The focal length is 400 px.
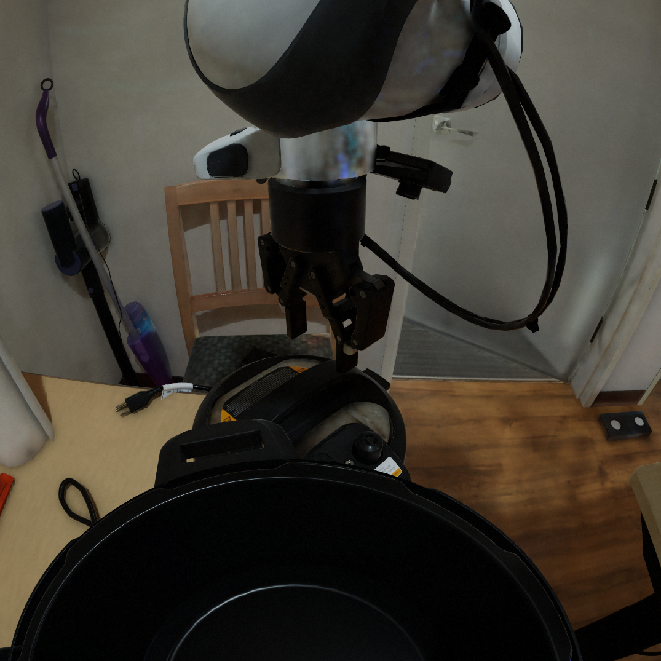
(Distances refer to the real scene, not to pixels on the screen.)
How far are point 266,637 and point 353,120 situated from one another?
32.8 centimetres

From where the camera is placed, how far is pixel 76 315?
43.96 inches

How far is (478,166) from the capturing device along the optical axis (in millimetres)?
1355

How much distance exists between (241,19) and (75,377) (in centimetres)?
131.9

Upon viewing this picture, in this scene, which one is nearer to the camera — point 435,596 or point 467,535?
point 467,535

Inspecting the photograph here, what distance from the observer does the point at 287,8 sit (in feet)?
0.30

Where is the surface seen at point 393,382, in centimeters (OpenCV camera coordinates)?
(26.1, 21.3, 164.3)

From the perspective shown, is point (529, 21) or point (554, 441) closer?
point (529, 21)

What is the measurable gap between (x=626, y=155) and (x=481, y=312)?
2.972 ft

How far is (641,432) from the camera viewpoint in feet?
4.46

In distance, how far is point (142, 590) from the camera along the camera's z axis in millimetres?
193

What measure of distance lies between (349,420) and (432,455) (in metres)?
1.02

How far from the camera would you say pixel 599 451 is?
1.34 metres

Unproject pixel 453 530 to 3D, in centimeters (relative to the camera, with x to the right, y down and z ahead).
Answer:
(6.0, 9.7, 17.3)

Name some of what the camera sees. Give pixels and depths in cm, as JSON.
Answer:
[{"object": "black power cord", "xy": [142, 398], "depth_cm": 50.3}, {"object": "black box", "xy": [639, 425], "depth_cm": 138.9}, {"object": "vacuum cleaner", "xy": [55, 214], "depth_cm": 85.4}, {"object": "steam valve", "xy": [363, 452], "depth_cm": 39.4}, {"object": "mop", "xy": [156, 356], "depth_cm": 128.1}, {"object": "white paper roll", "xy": [18, 415], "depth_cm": 39.2}]

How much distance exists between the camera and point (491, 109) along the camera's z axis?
120.7 cm

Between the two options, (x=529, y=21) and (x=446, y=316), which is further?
(x=446, y=316)

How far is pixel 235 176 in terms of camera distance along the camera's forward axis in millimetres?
259
